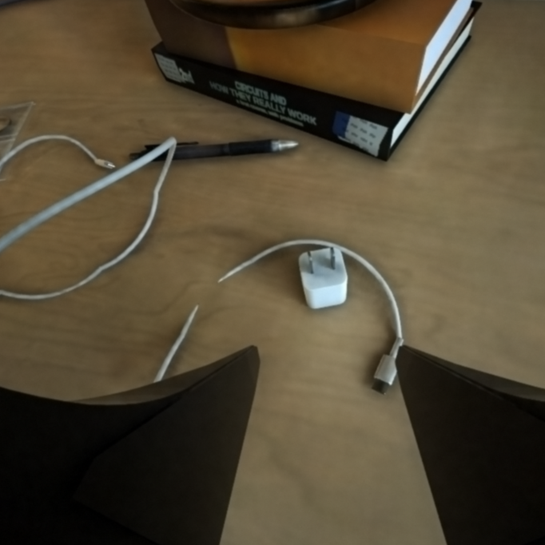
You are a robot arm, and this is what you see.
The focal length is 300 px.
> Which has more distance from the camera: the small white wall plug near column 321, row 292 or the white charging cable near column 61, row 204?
The small white wall plug.
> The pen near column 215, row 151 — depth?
25.4cm.
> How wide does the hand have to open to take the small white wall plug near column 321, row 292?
2.6cm.
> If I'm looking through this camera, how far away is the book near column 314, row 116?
24.7cm.
